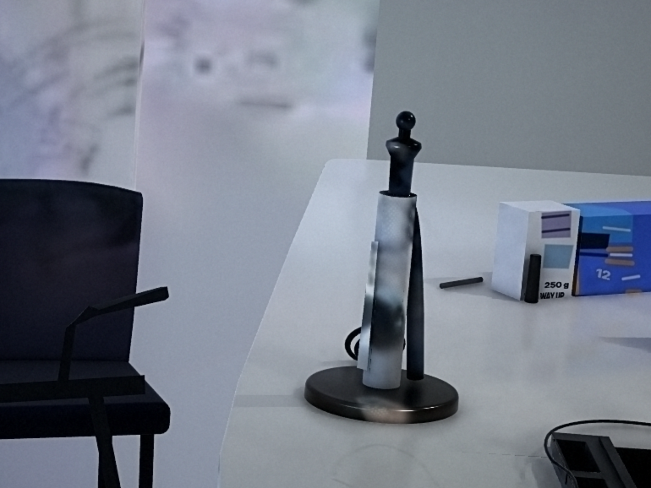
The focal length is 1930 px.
Q: From the camera's point of view, which is nearer: the point at (556,471) or the point at (94,241)?
A: The point at (556,471)
Q: If I'm looking through this camera, how far away is the white carton at (550,223)?
A: 8.8 ft
Q: Tell me how far into the scene the blue box at (610,236) sits, measured from the camera.
A: 9.0 ft
Q: distance from camera to the small black cylinder at (533,266)?
A: 8.8 ft
Q: i need the depth for the point at (412,124)
A: 6.8 ft
